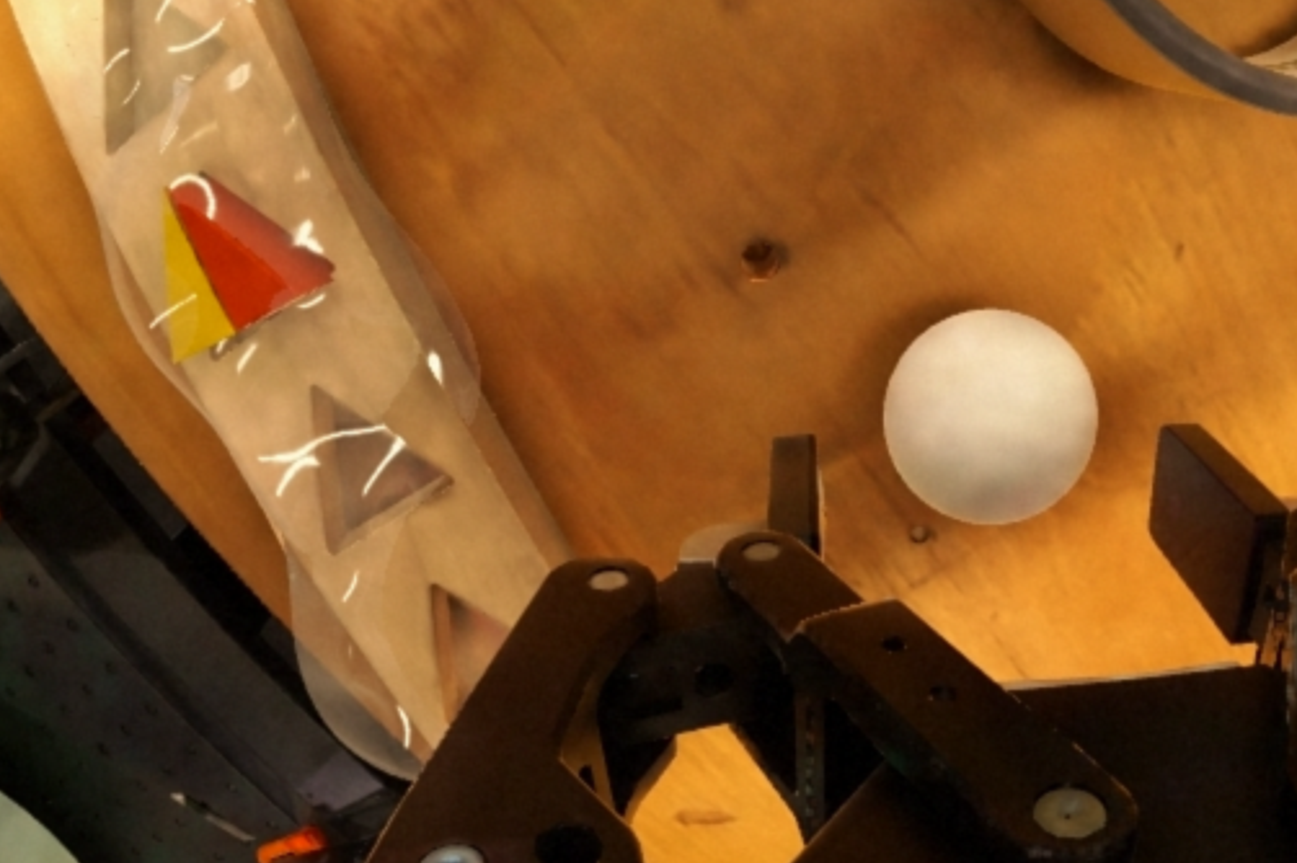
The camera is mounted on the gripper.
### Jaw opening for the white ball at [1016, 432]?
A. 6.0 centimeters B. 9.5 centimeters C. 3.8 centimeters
C.

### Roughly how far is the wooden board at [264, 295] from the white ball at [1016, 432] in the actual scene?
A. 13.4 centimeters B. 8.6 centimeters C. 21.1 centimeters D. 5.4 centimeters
A.

